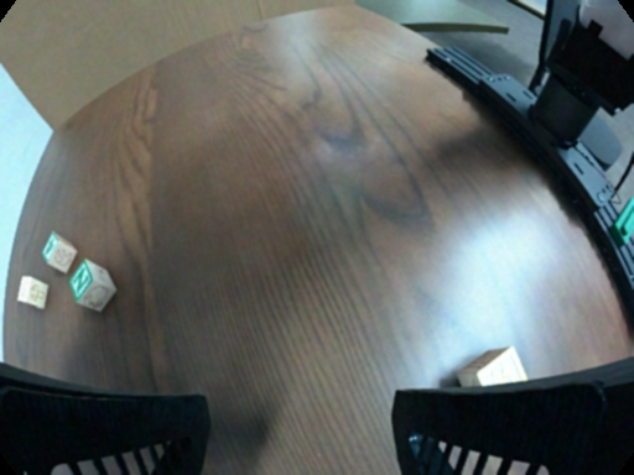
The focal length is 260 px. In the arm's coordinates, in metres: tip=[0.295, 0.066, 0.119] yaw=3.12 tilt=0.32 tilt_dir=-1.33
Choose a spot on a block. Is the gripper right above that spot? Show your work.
Block: at (91, 288)
Where the gripper would land: (322, 388)
Gap right in the picture: about -0.188 m
Gap up in the picture: about 0.052 m
Picture right, in the arm's axes = (cos(yaw), sin(yaw)) = (cos(3.12), sin(3.12)) = (-1.000, 0.022)
Picture up, in the arm's axes = (-sin(yaw), cos(yaw)) = (-0.022, -1.000)
Move = gap right * picture right + gap up * picture up = -0.188 * (-1.000, 0.022) + 0.052 * (-0.022, -1.000) = (0.187, -0.056) m
Target = tip + move = (0.295, 0.066) + (0.187, -0.056) = (0.482, 0.010) m
Distance to move = sqrt(0.187^2 + (-0.056)^2) = 0.195 m
Lined up (within 0.02 m)? 0.195 >= 0.02, so no
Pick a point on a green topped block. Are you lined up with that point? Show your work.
Green topped block: at (55, 251)
Where the gripper would land: (322, 388)
Gap right in the picture: about -0.276 m
Gap up in the picture: about 0.086 m
Picture right, in the arm's axes = (cos(yaw), sin(yaw)) = (cos(3.12), sin(3.12)) = (-1.000, 0.022)
Picture up, in the arm's axes = (-sin(yaw), cos(yaw)) = (-0.022, -1.000)
Move = gap right * picture right + gap up * picture up = -0.276 * (-1.000, 0.022) + 0.086 * (-0.022, -1.000) = (0.274, -0.092) m
Target = tip + move = (0.295, 0.066) + (0.274, -0.092) = (0.569, -0.026) m
Distance to move = sqrt(0.274^2 + (-0.092)^2) = 0.289 m
Lined up (within 0.02 m)? 0.289 >= 0.02, so no
